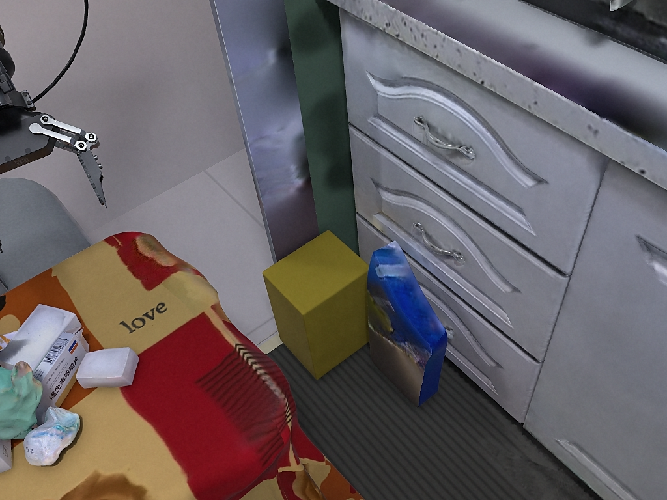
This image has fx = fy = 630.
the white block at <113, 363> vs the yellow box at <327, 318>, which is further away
The yellow box sits farther back.
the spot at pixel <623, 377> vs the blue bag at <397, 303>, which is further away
The blue bag at <397, 303> sits farther back.
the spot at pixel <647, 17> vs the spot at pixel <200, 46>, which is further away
The spot at pixel <200, 46> sits farther back.
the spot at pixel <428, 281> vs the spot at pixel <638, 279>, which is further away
The spot at pixel <428, 281> sits farther back.
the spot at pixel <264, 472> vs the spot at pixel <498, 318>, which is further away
The spot at pixel <498, 318> sits farther back.
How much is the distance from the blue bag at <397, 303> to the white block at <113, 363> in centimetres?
~50.7 cm
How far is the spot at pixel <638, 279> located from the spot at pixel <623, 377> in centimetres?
Best guess: 18.7 cm.
